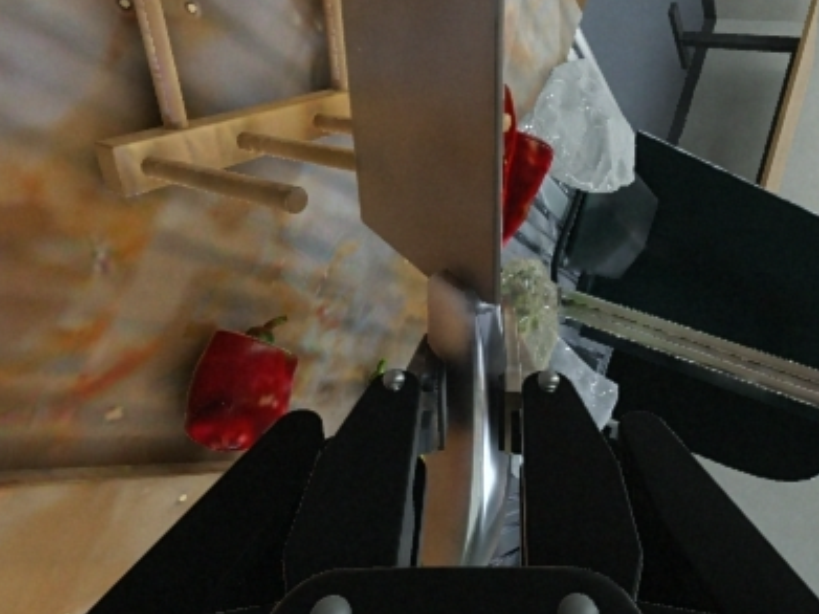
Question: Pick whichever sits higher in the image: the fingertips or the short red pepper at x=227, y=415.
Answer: the fingertips

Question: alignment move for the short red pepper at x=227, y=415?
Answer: left by 118 mm; down by 88 mm

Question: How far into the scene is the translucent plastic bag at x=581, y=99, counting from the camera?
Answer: about 534 mm

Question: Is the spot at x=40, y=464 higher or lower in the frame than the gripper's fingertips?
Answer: lower

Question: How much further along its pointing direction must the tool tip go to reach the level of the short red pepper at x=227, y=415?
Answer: about 68 mm

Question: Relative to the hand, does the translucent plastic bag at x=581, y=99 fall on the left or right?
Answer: right

